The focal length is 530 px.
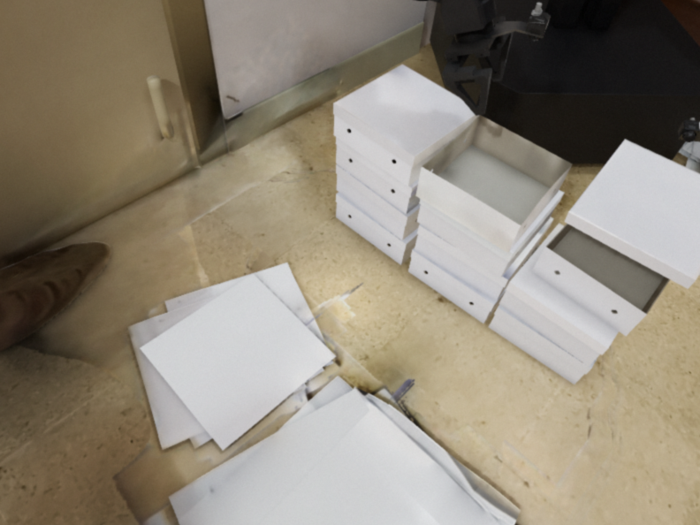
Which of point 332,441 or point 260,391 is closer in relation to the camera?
point 332,441

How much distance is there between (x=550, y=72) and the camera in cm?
116.4

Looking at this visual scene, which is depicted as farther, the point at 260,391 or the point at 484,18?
the point at 260,391

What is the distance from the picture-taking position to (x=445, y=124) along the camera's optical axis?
37.65 inches

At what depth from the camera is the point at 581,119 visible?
1.18 meters

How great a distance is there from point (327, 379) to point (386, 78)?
1.928 ft

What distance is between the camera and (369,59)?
1474 millimetres

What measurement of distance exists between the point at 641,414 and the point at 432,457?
41.7cm

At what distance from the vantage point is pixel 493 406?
96.2 centimetres

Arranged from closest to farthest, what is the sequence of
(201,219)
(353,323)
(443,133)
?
(443,133)
(353,323)
(201,219)

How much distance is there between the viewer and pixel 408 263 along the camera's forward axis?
3.753 feet

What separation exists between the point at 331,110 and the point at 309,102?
0.07 m

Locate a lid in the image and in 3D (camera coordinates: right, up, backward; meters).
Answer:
(656, 210), at (0.466, 0.079, -0.779)

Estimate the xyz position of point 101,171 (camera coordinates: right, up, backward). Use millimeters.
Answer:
(-498, 185, -1099)

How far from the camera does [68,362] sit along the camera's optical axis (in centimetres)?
97.4

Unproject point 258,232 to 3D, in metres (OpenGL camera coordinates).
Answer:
(-0.198, 0.065, -1.171)

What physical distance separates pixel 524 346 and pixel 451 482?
1.014 feet

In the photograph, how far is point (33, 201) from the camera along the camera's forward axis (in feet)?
3.39
